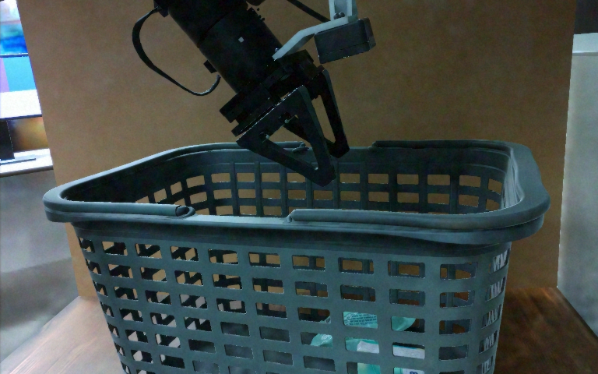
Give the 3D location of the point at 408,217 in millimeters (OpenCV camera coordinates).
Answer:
(71, 20, 323)

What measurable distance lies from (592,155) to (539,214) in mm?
407

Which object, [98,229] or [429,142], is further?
[429,142]

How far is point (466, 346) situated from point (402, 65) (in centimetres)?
39.4

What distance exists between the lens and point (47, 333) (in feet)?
2.545

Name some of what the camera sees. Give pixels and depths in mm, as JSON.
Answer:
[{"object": "dark grey plastic basket", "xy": [433, 235], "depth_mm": 316}]

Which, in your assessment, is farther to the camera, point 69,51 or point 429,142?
point 69,51

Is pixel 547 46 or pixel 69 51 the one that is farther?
pixel 69 51

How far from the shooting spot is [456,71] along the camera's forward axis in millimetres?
727

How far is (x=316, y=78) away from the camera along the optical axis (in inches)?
18.30

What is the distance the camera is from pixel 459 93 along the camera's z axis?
73.6 cm

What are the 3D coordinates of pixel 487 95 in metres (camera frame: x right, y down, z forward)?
(0.275, -0.134, 0.733)

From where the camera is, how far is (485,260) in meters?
0.341

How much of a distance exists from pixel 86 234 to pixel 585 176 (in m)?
0.625

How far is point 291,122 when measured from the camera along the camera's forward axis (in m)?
0.486

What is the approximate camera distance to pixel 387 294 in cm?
36.1

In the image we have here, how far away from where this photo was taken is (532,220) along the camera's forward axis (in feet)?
1.066

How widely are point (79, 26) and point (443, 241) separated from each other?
68.1 cm
